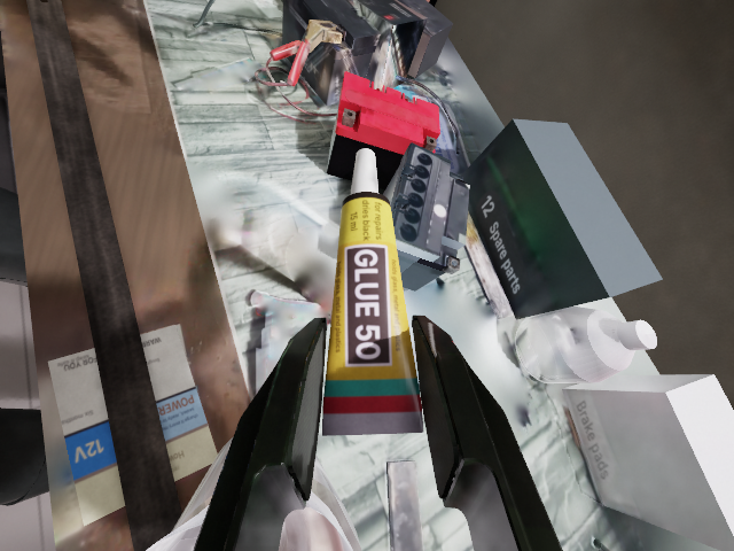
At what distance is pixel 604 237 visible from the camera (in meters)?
0.28

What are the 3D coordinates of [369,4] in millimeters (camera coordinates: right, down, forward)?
(4, -349, 343)

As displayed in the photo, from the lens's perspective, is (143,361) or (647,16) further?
(647,16)

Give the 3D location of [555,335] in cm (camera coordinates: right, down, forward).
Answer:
(19.8, 6.3, 28.0)

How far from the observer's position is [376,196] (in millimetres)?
99

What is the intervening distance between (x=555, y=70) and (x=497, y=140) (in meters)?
1.04

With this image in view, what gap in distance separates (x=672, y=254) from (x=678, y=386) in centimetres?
69.1

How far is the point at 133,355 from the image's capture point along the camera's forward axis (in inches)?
8.41

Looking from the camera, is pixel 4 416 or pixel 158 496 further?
pixel 4 416

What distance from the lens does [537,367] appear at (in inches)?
11.94

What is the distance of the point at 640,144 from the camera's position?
2.497ft

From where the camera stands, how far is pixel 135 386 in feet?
0.68

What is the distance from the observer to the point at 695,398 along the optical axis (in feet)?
0.83

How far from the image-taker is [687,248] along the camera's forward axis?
2.213 feet

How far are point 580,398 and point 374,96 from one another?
41.3 centimetres

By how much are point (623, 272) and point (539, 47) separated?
49.66 inches

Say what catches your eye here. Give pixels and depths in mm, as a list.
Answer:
- printed card [90, 432]: 192 mm
- translucent plastic bottle [567, 340]: 271 mm
- large grey box [520, 224]: 320 mm
- yellow glue tube [372, 381]: 87 mm
- long dark strip [71, 134]: 257 mm

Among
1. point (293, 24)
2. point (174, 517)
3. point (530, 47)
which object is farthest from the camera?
point (530, 47)
